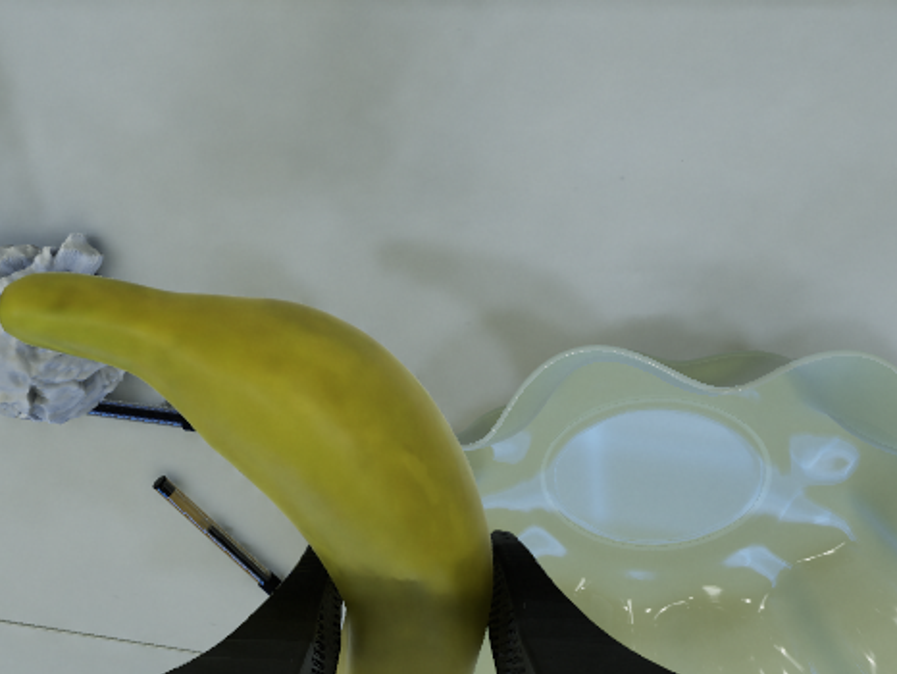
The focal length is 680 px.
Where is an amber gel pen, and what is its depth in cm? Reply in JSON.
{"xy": [208, 530], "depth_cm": 34.6}
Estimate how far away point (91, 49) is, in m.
0.215
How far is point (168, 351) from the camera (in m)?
0.116
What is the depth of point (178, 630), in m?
0.431
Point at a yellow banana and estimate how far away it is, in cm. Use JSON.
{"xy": [357, 420], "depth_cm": 11.4}
